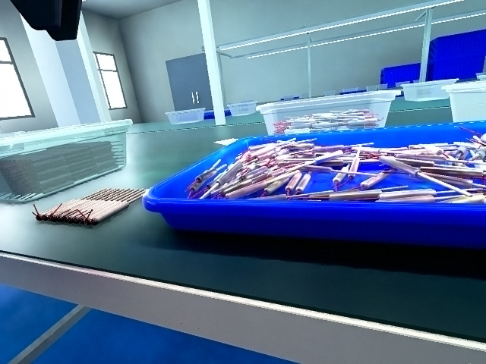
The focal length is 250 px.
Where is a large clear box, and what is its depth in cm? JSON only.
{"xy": [74, 163], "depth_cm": 31.8}
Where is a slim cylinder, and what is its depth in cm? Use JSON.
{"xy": [326, 169], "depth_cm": 21.8}
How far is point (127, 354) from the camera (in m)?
0.928
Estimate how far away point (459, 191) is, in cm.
15.4
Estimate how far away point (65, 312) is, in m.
1.168
